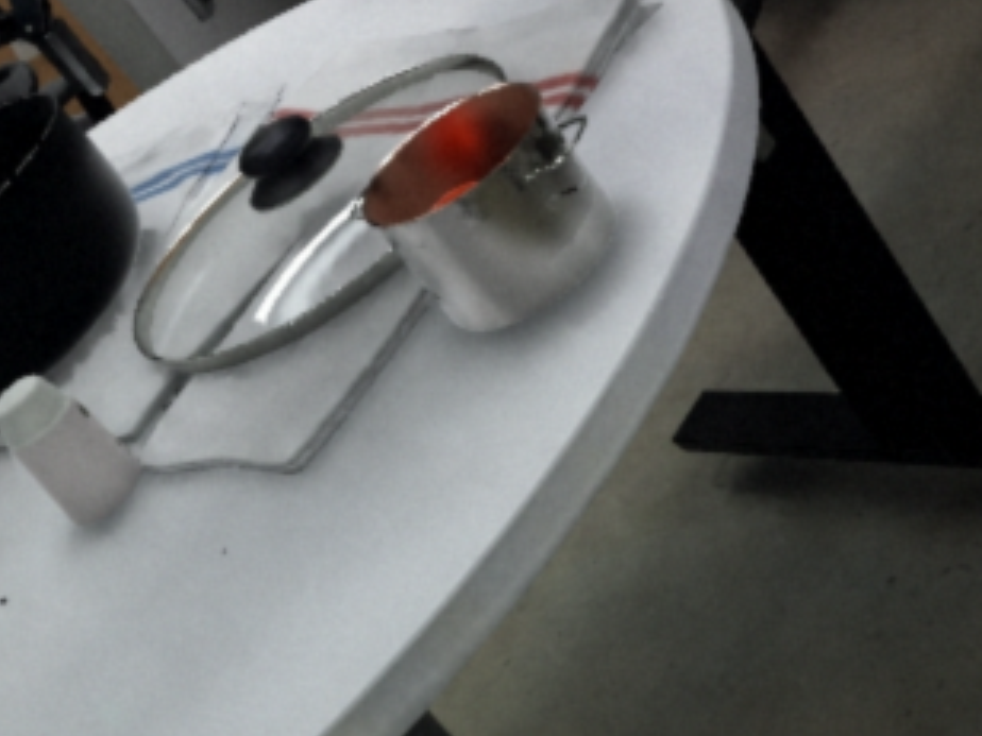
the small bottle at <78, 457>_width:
50mm
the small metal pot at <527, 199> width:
101mm
